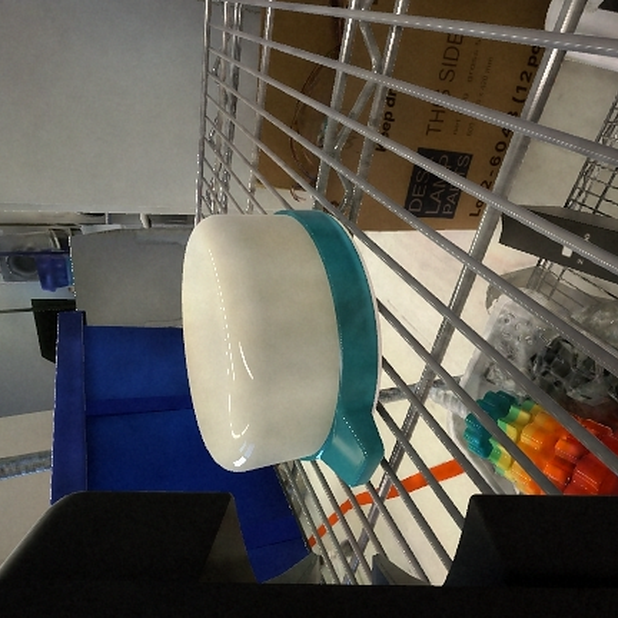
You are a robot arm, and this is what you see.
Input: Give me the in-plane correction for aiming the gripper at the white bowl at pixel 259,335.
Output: You point straight at the white bowl after moving 32 mm to the left and 62 mm up.
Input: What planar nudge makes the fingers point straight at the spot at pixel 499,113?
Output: Lining up the fingers on the spot at pixel 499,113 means moving them 41 mm to the right and 135 mm up.
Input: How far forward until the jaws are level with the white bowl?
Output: Measured along the approach axis, the fingertips are short of the white bowl by 42 mm.
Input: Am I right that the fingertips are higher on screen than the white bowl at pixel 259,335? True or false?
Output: False.
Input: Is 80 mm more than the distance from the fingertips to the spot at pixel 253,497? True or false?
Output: False
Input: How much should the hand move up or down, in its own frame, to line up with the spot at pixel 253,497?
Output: The gripper's vertical error to the spot at pixel 253,497, expressed in its own frame, is 89 mm down.
